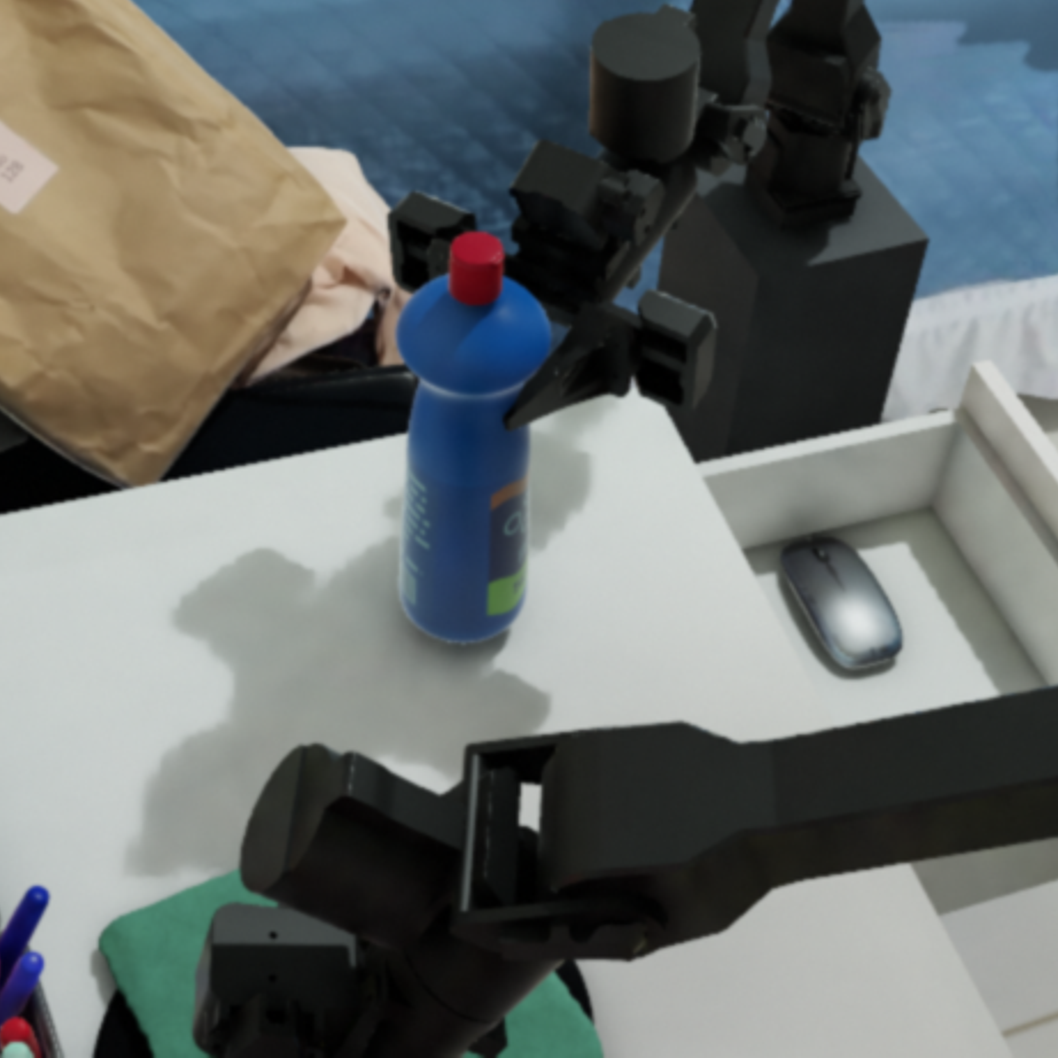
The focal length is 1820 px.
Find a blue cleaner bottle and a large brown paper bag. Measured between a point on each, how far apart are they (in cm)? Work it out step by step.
Blue cleaner bottle: at (446, 551), depth ~ 95.9 cm
Large brown paper bag: at (5, 203), depth ~ 112.0 cm
Difference across the image ~ 34.1 cm
Depth difference = 112.0 - 95.9 = 16.1 cm
Straight-line distance = sqrt(difference across the image**2 + depth difference**2) = sqrt(34.1**2 + 16.1**2) = 37.7 cm
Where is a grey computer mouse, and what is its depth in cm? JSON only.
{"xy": [841, 581], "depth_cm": 123.6}
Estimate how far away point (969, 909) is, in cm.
175.7
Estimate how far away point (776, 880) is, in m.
0.643
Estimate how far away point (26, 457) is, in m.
1.171
